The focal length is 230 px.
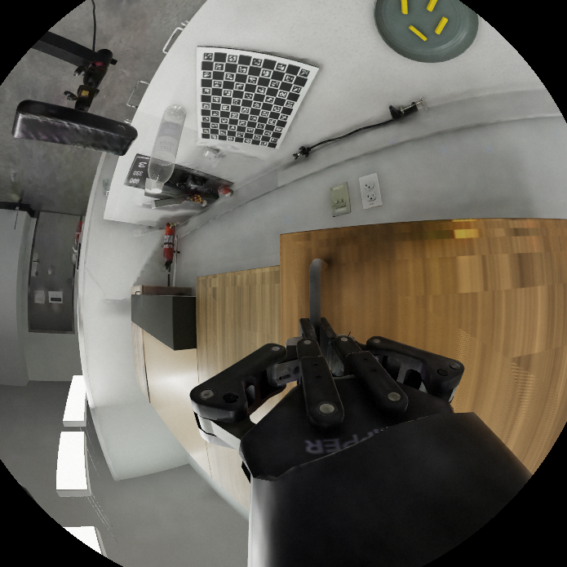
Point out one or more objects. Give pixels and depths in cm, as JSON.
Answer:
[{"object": "fire extinguisher", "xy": [167, 249], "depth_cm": 152.6}, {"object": "grey-green plate", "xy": [408, 53], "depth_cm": 27.0}, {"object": "checkerboard calibration board", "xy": [250, 103], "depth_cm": 49.6}, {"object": "black clamp", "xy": [396, 112], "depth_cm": 49.0}, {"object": "bottle", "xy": [157, 169], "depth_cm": 45.2}]

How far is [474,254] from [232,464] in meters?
0.731

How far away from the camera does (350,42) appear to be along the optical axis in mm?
289

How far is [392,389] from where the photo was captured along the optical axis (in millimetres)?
73

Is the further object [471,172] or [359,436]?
[471,172]

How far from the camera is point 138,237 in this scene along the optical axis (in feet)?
4.931

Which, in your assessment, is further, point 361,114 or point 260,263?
point 260,263

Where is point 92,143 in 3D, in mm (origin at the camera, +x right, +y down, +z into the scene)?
(-228, -166, 165)

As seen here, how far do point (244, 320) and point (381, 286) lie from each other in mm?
359

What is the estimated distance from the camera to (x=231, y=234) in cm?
113.7

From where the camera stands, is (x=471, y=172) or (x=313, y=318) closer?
(x=313, y=318)

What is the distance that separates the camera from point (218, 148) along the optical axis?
2.392ft

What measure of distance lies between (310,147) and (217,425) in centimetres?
86.3

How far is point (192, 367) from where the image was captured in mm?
663

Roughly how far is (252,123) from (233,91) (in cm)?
14.5

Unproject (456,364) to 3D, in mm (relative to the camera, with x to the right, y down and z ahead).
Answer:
(84, 40, 84)

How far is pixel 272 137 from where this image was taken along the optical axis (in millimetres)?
660

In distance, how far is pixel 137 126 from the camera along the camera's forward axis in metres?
0.519
